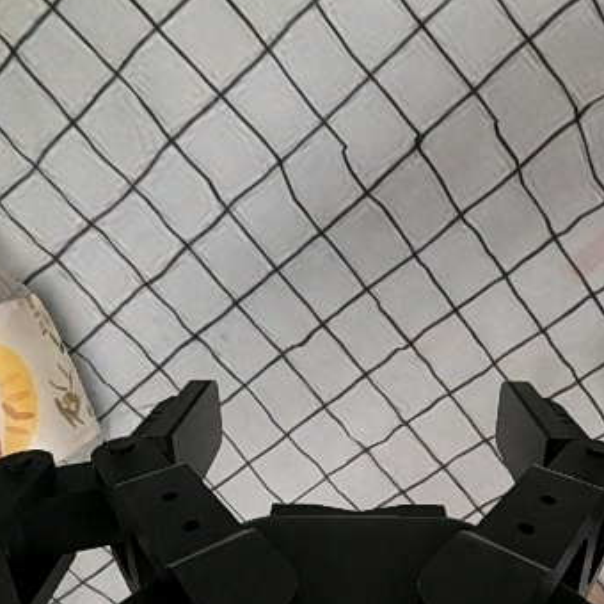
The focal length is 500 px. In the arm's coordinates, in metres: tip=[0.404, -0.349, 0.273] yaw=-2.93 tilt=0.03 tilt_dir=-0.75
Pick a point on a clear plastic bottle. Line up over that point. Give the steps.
Clear plastic bottle: at (11, 329)
Where the gripper would land: (363, 288)
Offset right in the image: about -0.209 m
Offset up in the image: about -0.016 m
Image right, in the arm's axes = (cos(yaw), sin(yaw)) = (cos(-2.93), sin(-2.93)) = (-0.978, -0.210)
Image up, in the arm's axes = (-sin(yaw), cos(yaw)) = (0.210, -0.978)
Move = offset right * image right + offset up * image up = -0.209 * (-0.978, -0.210) + (-0.016) * (0.210, -0.978) = (0.201, 0.060) m
Target = tip + move = (0.404, -0.349) + (0.201, 0.060) = (0.605, -0.289) m
Distance to move = sqrt(0.201^2 + 0.060^2) = 0.210 m
Lined up before moving (within 0.02 m)? 0.210 >= 0.02, so no
